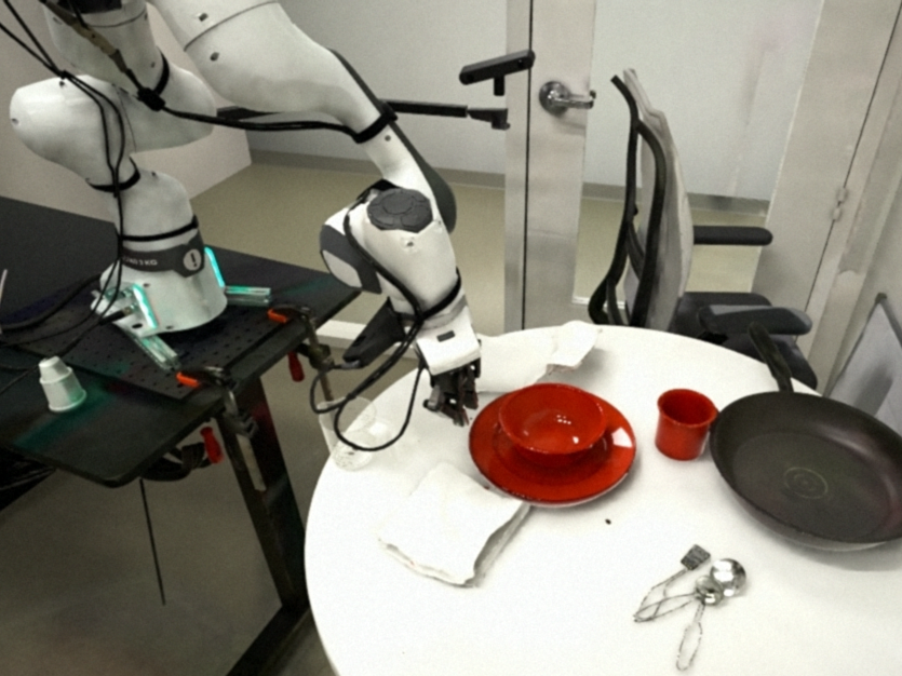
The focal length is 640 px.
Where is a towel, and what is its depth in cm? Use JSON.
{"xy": [451, 507], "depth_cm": 90.0}
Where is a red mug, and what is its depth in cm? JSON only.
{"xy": [691, 413], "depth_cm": 106.0}
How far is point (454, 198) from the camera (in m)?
0.81
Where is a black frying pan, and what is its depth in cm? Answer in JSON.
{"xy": [791, 451], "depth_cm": 104.4}
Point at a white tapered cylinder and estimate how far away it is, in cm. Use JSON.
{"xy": [59, 390], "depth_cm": 95.1}
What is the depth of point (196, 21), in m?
0.62
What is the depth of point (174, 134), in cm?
95.2
